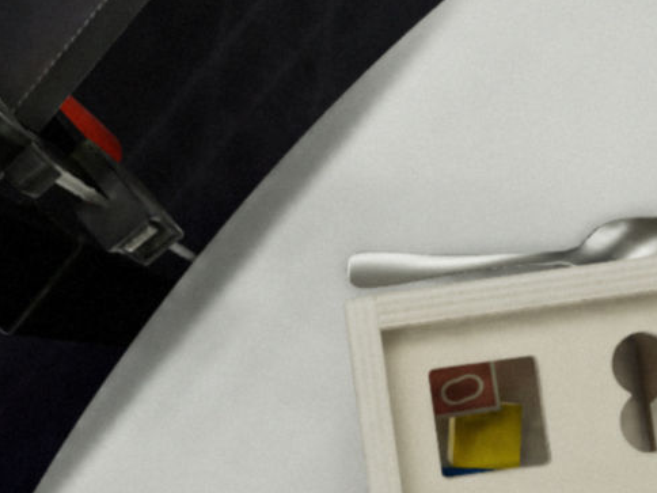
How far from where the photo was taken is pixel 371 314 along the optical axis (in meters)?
0.206

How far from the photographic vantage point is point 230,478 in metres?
0.340

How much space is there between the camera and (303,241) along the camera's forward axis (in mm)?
359

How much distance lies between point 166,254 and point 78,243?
67.7 cm

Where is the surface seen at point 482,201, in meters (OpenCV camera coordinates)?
(0.079, -0.021, 0.354)

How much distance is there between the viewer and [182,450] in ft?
1.131

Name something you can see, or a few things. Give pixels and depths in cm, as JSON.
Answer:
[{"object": "spoon", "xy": [361, 266], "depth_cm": 35.0}]

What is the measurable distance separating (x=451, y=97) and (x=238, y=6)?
0.921 metres

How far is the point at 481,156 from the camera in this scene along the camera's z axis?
1.178 ft

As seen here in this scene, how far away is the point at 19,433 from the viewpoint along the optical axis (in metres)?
1.113

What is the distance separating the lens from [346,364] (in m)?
0.345

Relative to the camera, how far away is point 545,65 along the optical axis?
0.365 m

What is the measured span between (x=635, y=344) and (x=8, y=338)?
1054 mm

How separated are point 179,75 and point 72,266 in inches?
30.50

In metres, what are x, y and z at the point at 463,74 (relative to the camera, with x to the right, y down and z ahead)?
(0.071, -0.086, 0.368)
